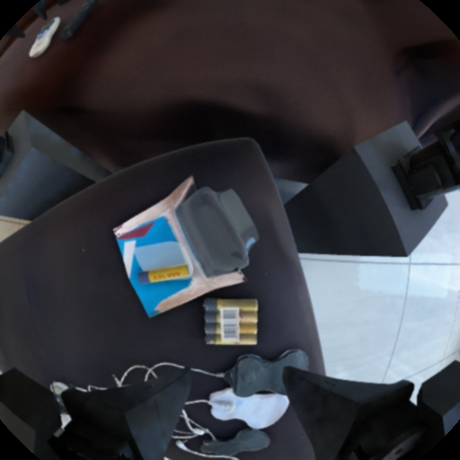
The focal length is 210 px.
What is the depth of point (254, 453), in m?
0.146
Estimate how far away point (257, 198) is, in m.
0.181
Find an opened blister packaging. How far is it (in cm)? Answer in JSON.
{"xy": [211, 248], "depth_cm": 14.1}
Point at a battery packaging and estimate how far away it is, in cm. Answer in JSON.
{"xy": [152, 252], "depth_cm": 16.2}
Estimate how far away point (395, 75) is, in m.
0.237
